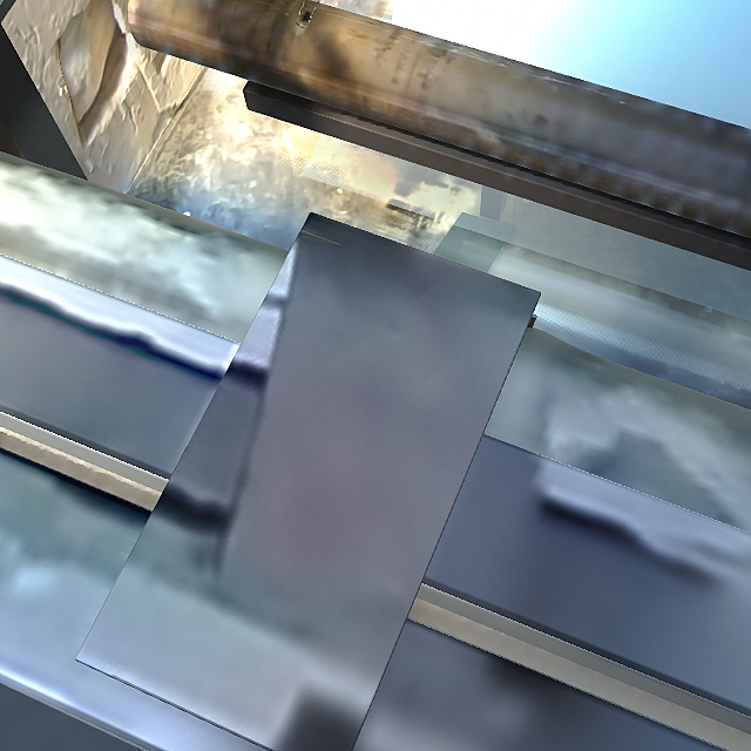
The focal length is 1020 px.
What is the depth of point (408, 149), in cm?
86.8
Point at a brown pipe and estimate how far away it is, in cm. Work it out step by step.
Position in the image: (563, 133)
Opposite edges: (433, 138), (462, 44)
Apparent size = sqrt((462 - 433)^2 + (138 - 44)^2) = 98 px
Physical size ≈ 7.5 cm
Distance = focal length * physical size / apparent size = 1020 * 7.5 / 98 = 78.1 cm
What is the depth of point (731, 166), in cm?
74.6
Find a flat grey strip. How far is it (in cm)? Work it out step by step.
Position in the image: (259, 548)
Opposite edges: (206, 721), (408, 246)
Apparent size = sqrt((408 - 206)^2 + (721 - 246)^2) = 516 px
Physical size ≈ 19.5 cm
Distance = focal length * physical size / apparent size = 1020 * 19.5 / 516 = 38.5 cm
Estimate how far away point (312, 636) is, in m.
0.36
